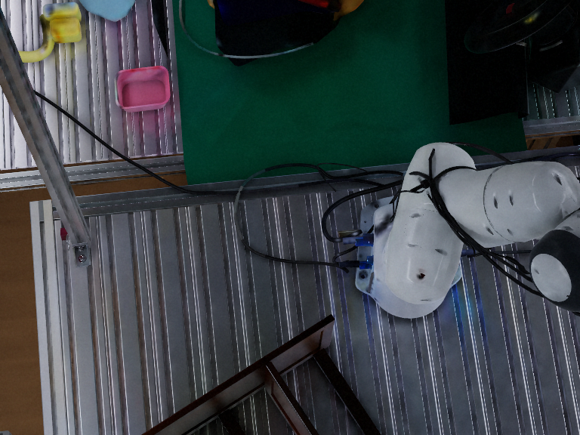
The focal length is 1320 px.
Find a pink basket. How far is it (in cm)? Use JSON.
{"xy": [131, 94], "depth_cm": 249.6}
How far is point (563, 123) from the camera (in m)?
2.512
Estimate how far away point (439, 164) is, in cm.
198.2
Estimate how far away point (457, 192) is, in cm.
188.9
